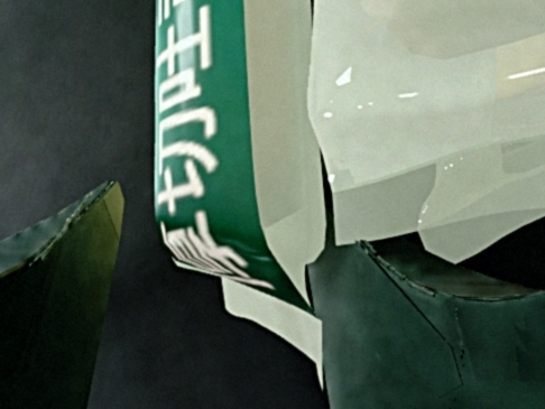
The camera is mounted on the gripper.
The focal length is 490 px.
The estimated depth of pixel (70, 378) from the camera is 10.5 cm.
In this image, pixel (70, 390) is behind the wrapped bread pack at pixel (221, 186) by roughly 2.6 cm.
Looking through the camera, pixel (11, 326) is about 7.5 cm away.
Between pixel (34, 401) and pixel (79, 393), the one that lies farther from the camera is pixel (79, 393).
The depth at pixel (234, 224) is 7.9 cm.
